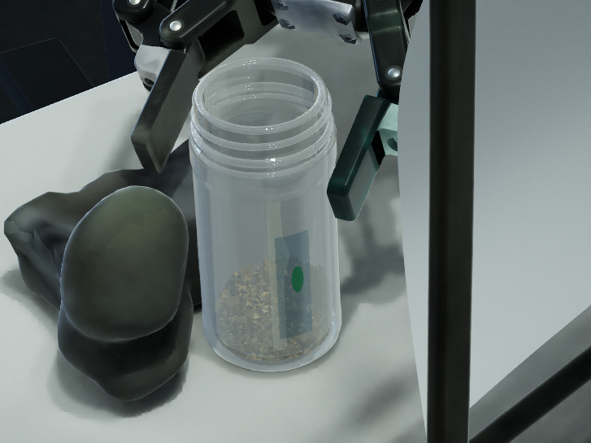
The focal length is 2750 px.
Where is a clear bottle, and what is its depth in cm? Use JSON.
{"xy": [280, 180], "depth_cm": 87.5}
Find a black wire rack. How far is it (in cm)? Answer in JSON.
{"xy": [444, 22], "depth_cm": 70.5}
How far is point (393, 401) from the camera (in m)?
0.911
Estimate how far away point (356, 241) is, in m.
0.983
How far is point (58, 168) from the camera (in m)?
1.031
